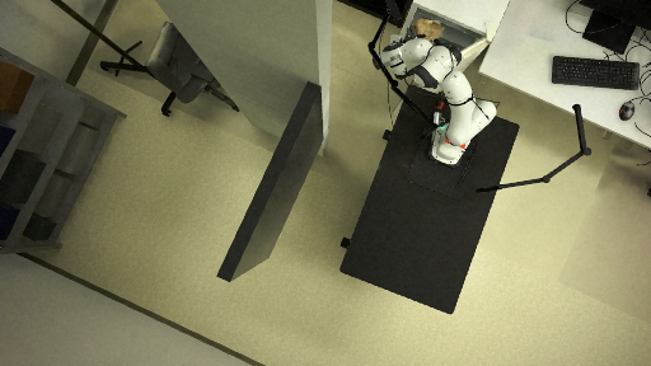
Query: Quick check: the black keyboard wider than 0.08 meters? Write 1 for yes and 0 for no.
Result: 1
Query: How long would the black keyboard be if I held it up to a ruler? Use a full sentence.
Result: In real life, the black keyboard is about 0.5 meters long.
